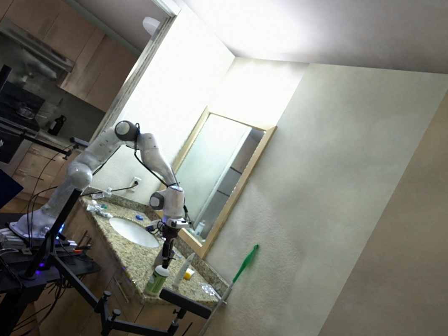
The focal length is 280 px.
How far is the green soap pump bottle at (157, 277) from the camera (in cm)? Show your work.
Real size ≈ 12.6 cm
Edges: (149, 293), (163, 268)
Apparent size = √((163 - 149)² + (293 - 268)²) = 29 px
Distance = focal length · real size / apparent size = 280 · 12.6 / 29 = 121.7 cm
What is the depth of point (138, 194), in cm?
236.8
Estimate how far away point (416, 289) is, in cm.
114.3
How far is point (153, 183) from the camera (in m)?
2.43
